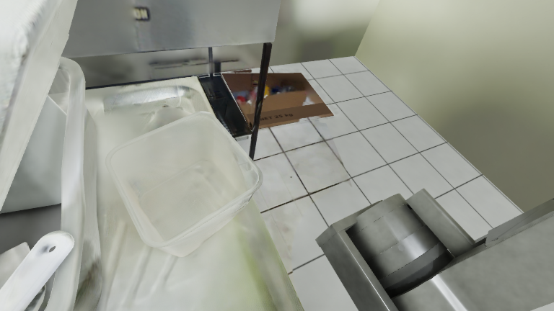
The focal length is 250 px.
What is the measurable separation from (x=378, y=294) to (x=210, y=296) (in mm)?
206

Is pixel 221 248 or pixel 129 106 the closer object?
pixel 221 248

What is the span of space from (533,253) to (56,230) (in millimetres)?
429

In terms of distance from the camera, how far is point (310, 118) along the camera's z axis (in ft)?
5.900

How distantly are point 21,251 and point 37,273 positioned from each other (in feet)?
0.312

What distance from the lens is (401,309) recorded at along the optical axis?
6.19 inches

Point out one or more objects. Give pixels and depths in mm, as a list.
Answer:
- translucent plastic box (167, 179): 355 mm
- white handled utensil (14, 299): 170 mm

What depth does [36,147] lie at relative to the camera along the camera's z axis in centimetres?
27.0

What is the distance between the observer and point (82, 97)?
1.009 feet

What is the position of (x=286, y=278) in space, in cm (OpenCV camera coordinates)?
(1.2, 15.2, 30.6)

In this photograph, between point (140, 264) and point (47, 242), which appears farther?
point (140, 264)

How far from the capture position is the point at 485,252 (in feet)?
0.466

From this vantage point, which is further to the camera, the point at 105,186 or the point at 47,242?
the point at 105,186

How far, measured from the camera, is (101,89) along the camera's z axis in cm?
42.2

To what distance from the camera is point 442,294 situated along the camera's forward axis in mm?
149

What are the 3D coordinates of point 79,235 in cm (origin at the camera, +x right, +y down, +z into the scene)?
(-16.8, 6.8, 21.1)

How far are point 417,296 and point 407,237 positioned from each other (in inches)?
1.40

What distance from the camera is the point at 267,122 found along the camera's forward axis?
169.9 cm
